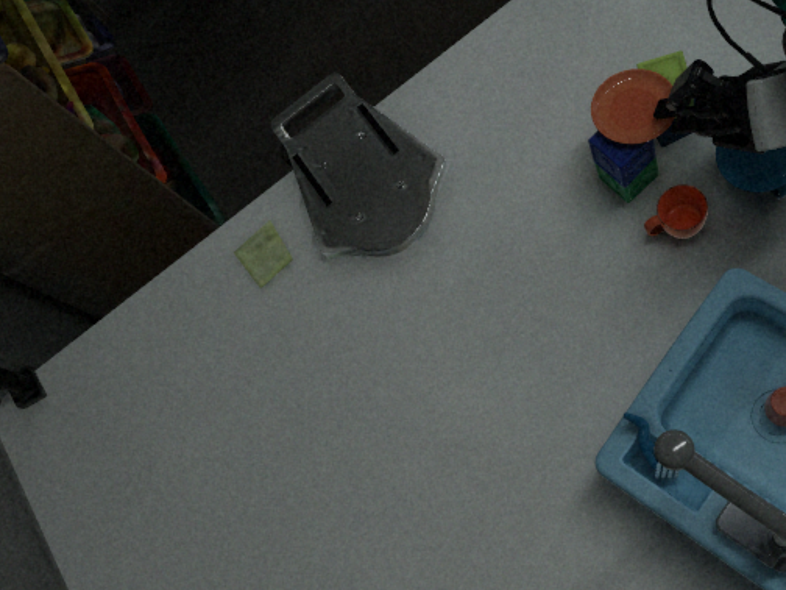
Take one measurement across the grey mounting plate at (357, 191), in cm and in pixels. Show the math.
Actual span ≈ 17.4 cm
Edges: (311, 222), (392, 120)
Span in the image = √((392 − 311)² + (222 − 120)²) = 130 px
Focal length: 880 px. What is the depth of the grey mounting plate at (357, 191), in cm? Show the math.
Depth = focal length × actual span / span in the image = 880 × 17.4 / 130 = 117.8 cm
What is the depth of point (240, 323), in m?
1.17
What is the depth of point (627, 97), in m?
1.01
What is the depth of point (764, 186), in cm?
100.9
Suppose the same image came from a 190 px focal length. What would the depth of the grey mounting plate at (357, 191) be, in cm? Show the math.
Depth = focal length × actual span / span in the image = 190 × 17.4 / 130 = 25.4 cm
